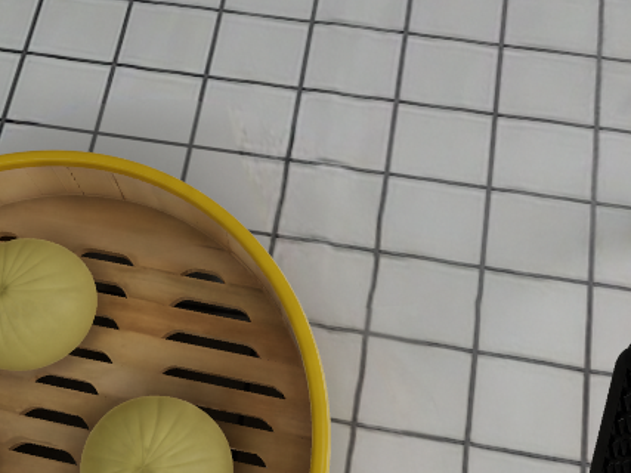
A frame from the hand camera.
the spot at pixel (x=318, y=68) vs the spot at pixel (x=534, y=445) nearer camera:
the spot at pixel (x=534, y=445)
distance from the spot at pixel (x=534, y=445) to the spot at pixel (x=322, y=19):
227mm
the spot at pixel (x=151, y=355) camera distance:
328mm
